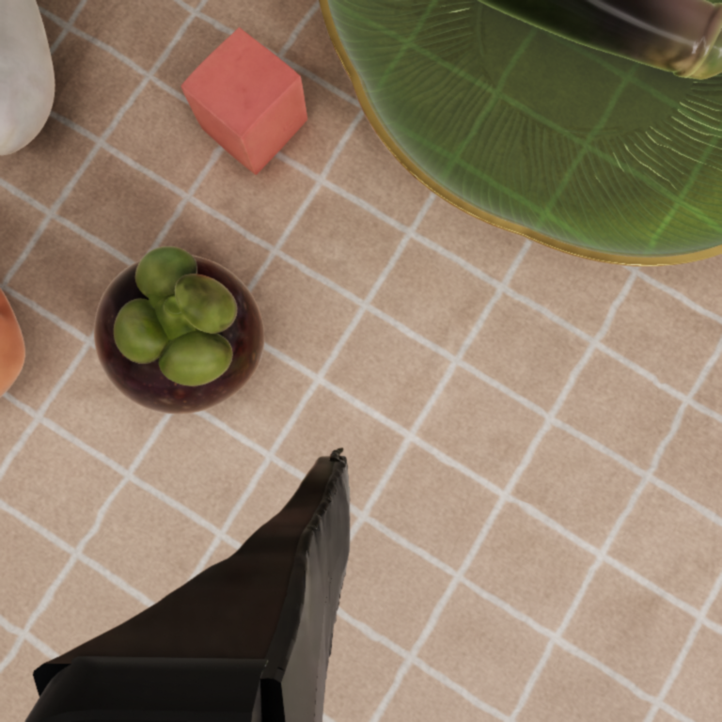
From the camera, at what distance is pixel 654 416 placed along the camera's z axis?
246 mm

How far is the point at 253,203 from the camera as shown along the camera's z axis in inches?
10.12

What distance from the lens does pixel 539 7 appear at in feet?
0.77

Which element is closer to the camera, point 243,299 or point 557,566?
point 243,299

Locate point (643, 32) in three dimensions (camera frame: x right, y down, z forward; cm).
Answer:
(11.7, -13.6, 23.2)

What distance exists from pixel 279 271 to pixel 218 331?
0.07 meters

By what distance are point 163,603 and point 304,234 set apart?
209mm

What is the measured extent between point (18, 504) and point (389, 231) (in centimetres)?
20.1

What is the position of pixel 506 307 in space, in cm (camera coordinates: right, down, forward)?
(6.5, -2.4, 25.0)

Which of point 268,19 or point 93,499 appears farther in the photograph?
point 268,19

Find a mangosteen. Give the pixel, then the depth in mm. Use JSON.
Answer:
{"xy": [143, 336], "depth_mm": 185}

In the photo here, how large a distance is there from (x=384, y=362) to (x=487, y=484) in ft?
0.23

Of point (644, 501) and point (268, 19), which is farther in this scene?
point (268, 19)

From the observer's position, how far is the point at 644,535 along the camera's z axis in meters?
0.24

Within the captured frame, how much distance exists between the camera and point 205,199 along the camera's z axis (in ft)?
0.84

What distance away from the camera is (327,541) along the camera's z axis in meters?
0.09

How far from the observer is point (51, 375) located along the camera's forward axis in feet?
0.81

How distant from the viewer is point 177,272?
7.56 inches

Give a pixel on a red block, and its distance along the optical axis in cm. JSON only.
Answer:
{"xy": [250, 98], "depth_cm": 22.6}
